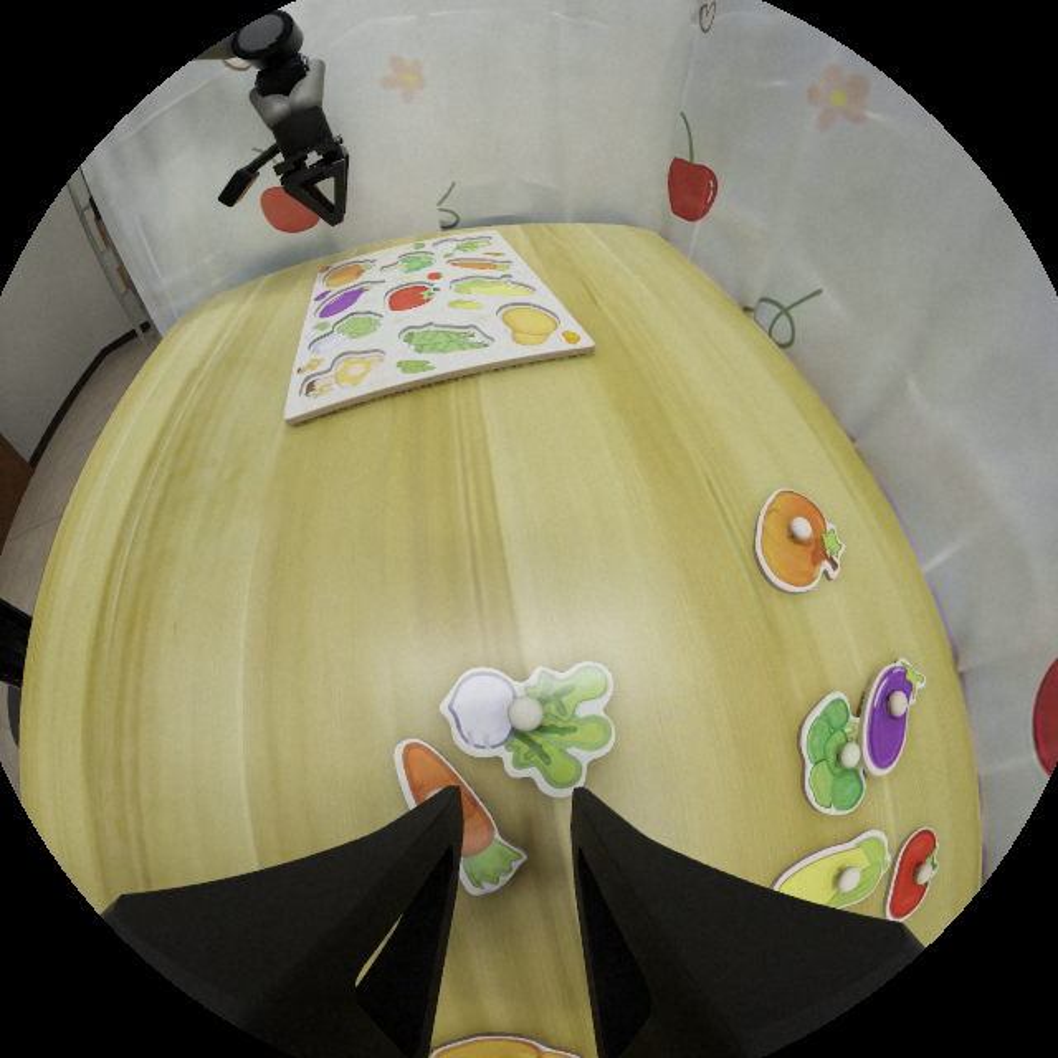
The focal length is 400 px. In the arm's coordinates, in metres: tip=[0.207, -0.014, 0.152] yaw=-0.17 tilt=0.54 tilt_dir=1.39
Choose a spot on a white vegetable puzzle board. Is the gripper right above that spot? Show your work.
White vegetable puzzle board: pixel (367, 351)
Where the gripper would land: (520, 779)
Error right in the image ~ -0.118 m
Error up in the image ~ 0.267 m
Image right, in the arm's axes = (cos(yaw), sin(yaw)) = (cos(-0.17), sin(-0.17)) = (0.986, -0.169)
Image up, in the arm's axes = (-sin(yaw), cos(yaw)) = (0.169, 0.986)
Move = error right * image right + error up * image up = -0.118 * (0.986, -0.169) + 0.267 * (0.169, 0.986) = (-0.071, 0.283) m
Goal = tip + move = (0.207, -0.014) + (-0.071, 0.283) = (0.136, 0.269) m
Length of the move = sqrt((-0.071)**2 + 0.283**2) = 0.292 m
Lined up (within 0.02 m)? 0.292 >= 0.02, so no
